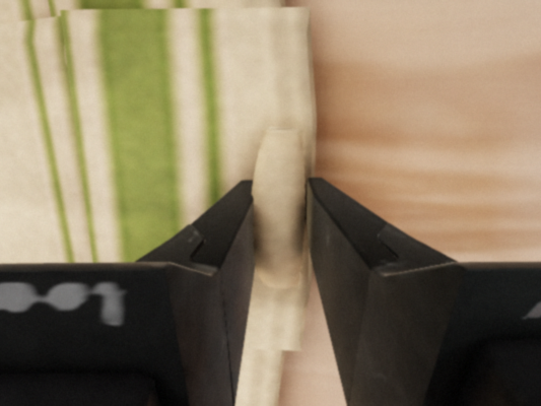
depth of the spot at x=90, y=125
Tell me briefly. Around 4.3 in.
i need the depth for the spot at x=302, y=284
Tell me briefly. Estimated at 4.6 in.
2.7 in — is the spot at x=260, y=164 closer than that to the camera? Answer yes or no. no
